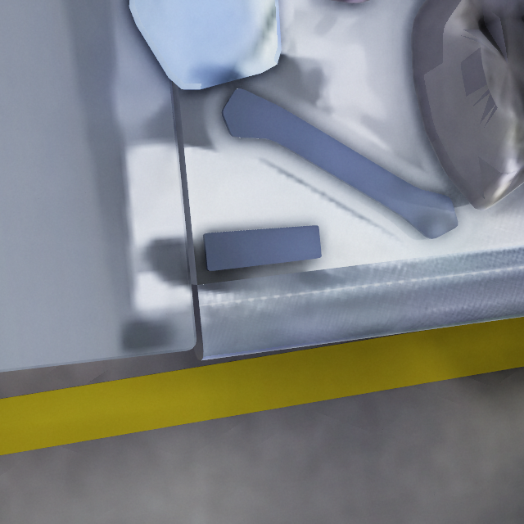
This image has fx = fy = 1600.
Find the depth of the blue-grey block at (228, 251). Tell me briefly.
120 centimetres from the camera.
depth from camera for the grey-brown bag at (503, 132)
Tell me briefly.
Looks like 119 centimetres.
how big is the blue-grey block at (228, 251) lengthwise
Tell me briefly.
Approximately 9 centimetres.
How wide does the hand have to open to take the blue-grey block at (228, 251)? Answer in a sentence.
I'd estimate 3 centimetres.
distance camera the blue-grey wrench at (412, 203)
Answer in a sentence.
I'd estimate 123 centimetres.
